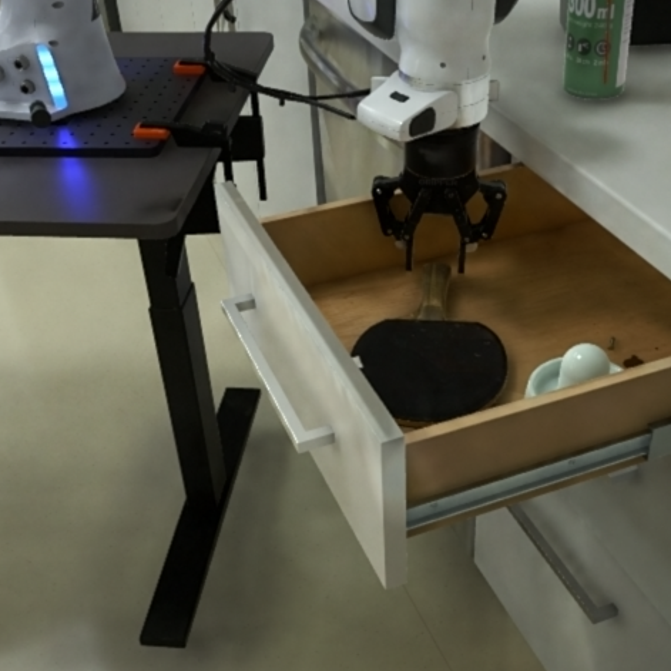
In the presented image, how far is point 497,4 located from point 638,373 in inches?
16.37

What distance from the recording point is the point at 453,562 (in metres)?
1.668

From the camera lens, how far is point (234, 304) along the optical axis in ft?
3.204

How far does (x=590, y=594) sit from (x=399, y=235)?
0.498 meters

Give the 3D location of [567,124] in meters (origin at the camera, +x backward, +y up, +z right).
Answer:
(-1.017, 0.216, 0.239)

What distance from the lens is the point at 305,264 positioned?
3.537 ft

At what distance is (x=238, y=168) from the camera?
7.831ft

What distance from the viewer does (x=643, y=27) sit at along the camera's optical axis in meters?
1.173

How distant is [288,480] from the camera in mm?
1857

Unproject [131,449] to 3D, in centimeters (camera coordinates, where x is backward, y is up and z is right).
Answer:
(-195.6, -22.7, -40.4)

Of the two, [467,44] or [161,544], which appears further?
[161,544]

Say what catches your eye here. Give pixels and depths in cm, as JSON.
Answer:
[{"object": "base cupboard door", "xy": [171, 13], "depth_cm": 270.5}]

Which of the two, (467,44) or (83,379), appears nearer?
(467,44)

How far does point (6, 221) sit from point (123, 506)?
87.9 cm

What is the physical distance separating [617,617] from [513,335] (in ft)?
1.234

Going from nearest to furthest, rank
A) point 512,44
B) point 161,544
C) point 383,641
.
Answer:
point 512,44
point 383,641
point 161,544

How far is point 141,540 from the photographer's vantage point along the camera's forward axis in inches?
68.87

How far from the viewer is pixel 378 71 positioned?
1.387 meters
